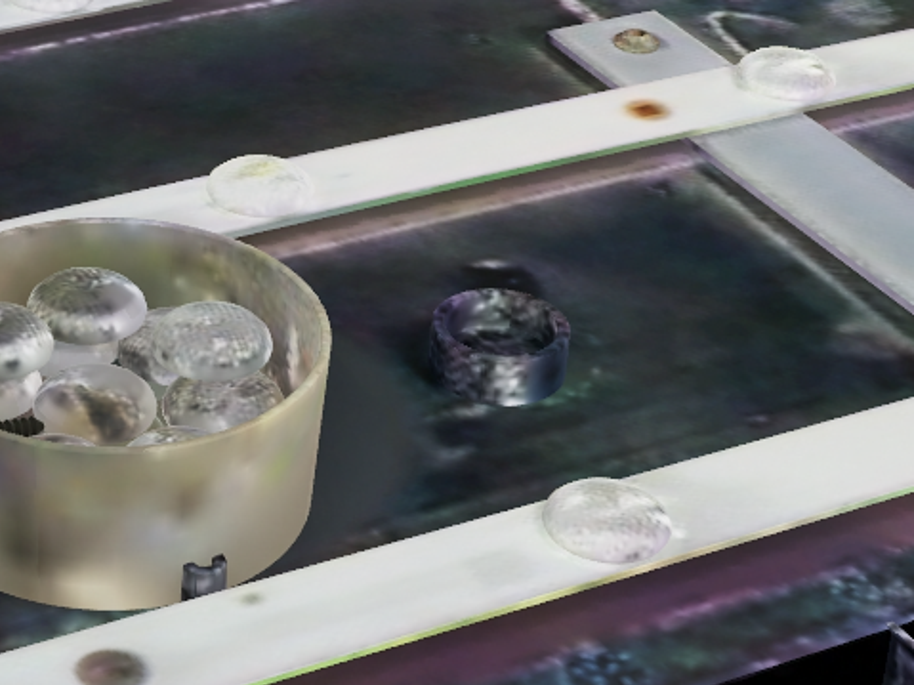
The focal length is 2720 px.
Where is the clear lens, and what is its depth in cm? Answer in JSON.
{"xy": [226, 327], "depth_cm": 34.5}
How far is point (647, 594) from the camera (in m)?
0.33
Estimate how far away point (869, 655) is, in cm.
33.0
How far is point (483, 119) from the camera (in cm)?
42.3
